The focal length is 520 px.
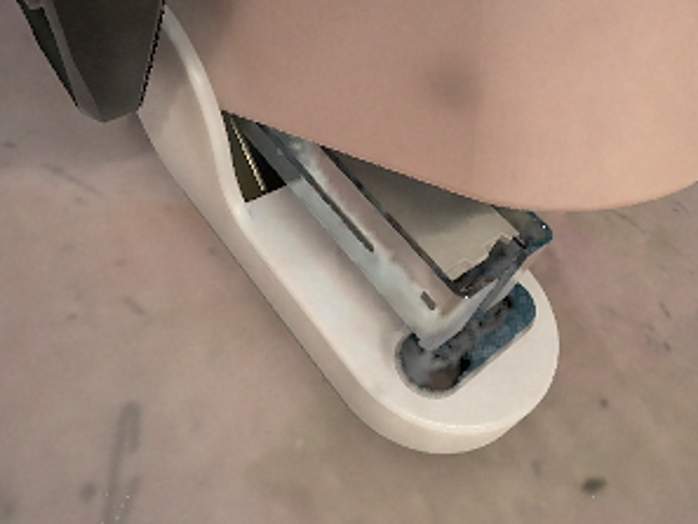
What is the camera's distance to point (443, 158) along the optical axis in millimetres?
33

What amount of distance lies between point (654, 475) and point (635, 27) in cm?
5.6

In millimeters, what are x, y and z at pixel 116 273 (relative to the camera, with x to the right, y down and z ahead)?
(-28, 1, 65)

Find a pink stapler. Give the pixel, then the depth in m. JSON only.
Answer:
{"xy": [379, 184], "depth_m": 0.053}

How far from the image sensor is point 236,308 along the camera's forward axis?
0.213 feet

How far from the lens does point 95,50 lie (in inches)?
1.56

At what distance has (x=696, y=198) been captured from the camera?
9.1 cm

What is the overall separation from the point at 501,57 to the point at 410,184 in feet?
0.091

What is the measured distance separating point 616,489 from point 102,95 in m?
0.068

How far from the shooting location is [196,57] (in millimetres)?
53

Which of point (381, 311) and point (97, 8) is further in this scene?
point (381, 311)

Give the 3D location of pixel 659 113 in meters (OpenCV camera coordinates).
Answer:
(0.016, -0.008, 0.026)

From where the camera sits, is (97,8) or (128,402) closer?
(97,8)

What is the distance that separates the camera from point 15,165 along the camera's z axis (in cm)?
7.2

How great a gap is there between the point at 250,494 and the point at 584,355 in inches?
1.78

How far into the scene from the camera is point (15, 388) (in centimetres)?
5.6

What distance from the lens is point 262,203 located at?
6.3 cm
